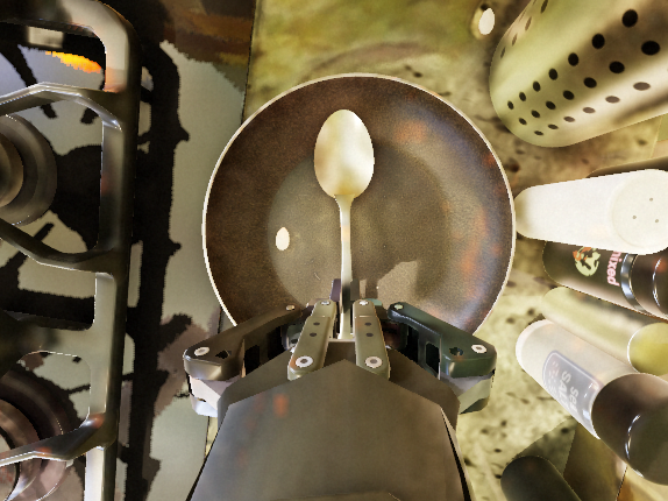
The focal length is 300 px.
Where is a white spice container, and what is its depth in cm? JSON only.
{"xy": [595, 219], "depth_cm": 14.5}
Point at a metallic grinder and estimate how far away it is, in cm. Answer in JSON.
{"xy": [645, 339], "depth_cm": 15.8}
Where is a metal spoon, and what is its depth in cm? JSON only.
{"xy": [339, 145], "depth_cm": 20.5}
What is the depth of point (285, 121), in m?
0.20
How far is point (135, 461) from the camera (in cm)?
26.0
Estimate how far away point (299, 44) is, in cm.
21.9
